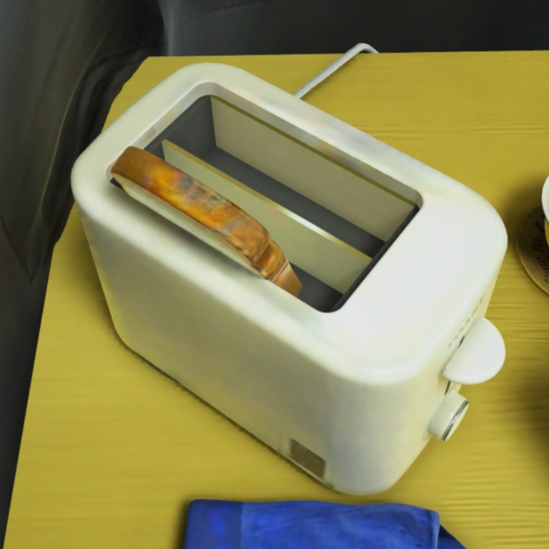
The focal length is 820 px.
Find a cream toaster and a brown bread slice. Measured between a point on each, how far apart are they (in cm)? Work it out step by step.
Cream toaster: pixel (383, 295), depth ≈ 37.9 cm
Brown bread slice: pixel (194, 209), depth ≈ 35.1 cm
Gap across the image ≈ 9.3 cm
Depth gap = 37.9 - 35.1 = 2.8 cm
Distance = sqrt(gap across the image^2 + depth gap^2) = sqrt(9.3^2 + 2.8^2) = 9.7 cm
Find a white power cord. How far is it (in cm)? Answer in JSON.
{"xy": [314, 82], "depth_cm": 64.3}
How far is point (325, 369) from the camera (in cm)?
36.6
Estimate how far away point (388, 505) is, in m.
0.469
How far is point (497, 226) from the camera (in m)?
0.400
